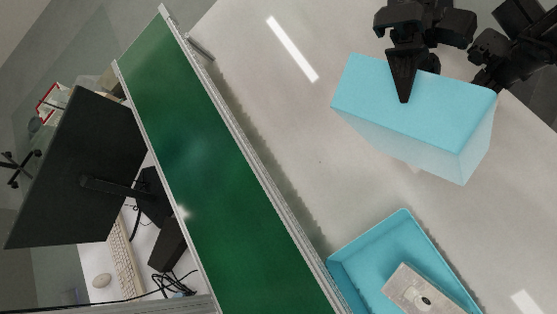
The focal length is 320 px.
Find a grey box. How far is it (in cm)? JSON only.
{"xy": [418, 290], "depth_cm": 67.4}
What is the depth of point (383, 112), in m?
0.492
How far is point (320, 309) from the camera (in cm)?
67.4
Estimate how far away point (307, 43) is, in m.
1.049
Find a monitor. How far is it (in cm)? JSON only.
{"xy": [79, 205], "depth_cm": 111.8}
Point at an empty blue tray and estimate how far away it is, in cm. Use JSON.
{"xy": [452, 127], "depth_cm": 44.1}
